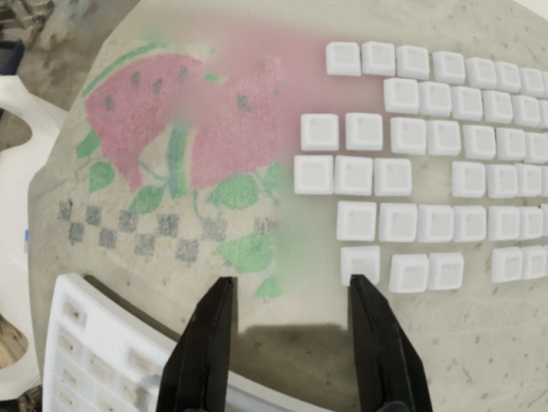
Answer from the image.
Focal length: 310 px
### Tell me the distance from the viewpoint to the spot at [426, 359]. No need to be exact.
5 inches.

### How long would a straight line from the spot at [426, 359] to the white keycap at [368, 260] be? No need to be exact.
2 inches.

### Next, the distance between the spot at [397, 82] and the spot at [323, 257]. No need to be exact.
3 inches.

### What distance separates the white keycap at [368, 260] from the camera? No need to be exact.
5 inches.

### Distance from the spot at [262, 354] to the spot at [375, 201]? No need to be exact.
3 inches.

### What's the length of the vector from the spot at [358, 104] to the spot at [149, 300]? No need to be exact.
5 inches.

